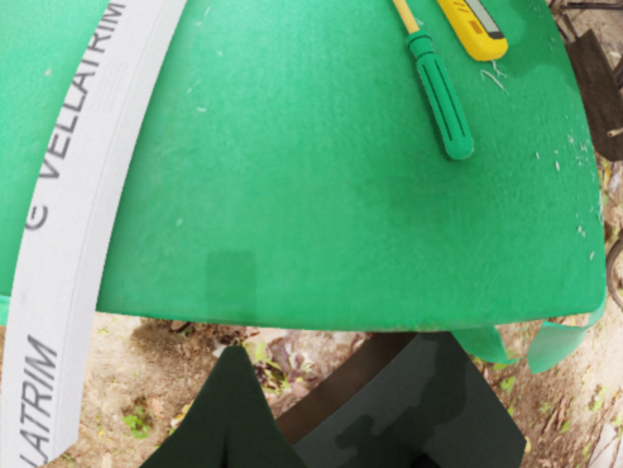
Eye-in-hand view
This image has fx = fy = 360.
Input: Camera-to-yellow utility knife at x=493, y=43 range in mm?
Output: 212 mm
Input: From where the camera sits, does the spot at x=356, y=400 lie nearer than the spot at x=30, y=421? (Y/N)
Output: N
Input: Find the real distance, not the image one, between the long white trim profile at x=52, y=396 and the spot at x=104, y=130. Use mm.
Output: 134 mm
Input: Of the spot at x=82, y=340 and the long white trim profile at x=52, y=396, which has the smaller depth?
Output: The long white trim profile at x=52, y=396
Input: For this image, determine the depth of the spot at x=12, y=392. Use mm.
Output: 121 mm
